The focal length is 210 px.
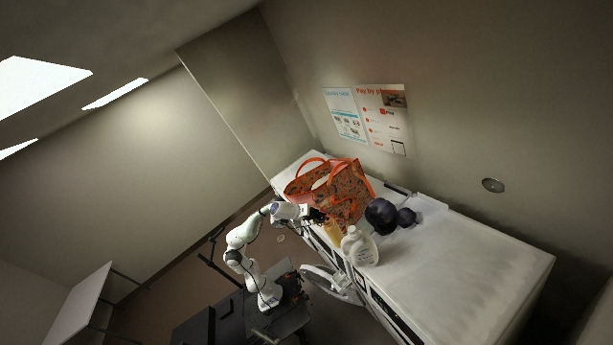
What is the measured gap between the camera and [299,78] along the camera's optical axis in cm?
214.6

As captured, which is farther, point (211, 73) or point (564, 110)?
point (211, 73)

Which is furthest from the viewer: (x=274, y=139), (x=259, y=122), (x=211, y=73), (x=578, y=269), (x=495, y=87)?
(x=274, y=139)

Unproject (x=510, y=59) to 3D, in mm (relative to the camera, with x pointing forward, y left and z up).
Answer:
(773, -745, 412)

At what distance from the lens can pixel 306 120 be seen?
2.536 metres

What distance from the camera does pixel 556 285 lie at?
1227 millimetres

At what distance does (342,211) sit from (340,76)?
100.9cm

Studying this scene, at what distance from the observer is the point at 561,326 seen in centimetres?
139.4

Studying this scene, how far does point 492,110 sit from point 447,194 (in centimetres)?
71.4

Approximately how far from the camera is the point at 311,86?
205.4cm

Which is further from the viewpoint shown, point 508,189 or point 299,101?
point 299,101

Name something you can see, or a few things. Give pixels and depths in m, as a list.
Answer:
- white jug (366, 246): 1.110 m
- yellow water bottle (331, 233): 1.288 m

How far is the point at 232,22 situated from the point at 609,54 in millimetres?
2207

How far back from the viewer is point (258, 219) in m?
1.261

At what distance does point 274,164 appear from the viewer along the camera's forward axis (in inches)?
99.39

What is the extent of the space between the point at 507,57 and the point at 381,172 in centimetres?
129.9

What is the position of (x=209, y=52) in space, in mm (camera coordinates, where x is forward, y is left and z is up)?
(1856, 853, 1055)

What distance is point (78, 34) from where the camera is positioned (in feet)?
2.138
